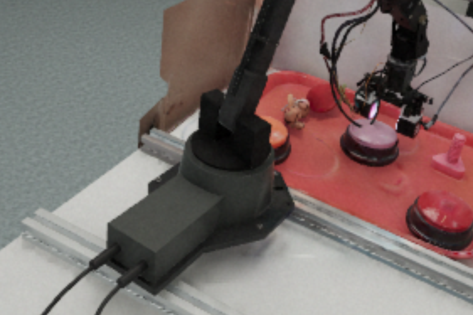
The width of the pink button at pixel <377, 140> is 0.083 meters.
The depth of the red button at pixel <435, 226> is 0.780 meters.
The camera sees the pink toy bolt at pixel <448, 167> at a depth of 0.921 meters.
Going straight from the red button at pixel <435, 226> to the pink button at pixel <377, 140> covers 0.167 meters.
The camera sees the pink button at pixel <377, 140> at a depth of 0.907 meters.
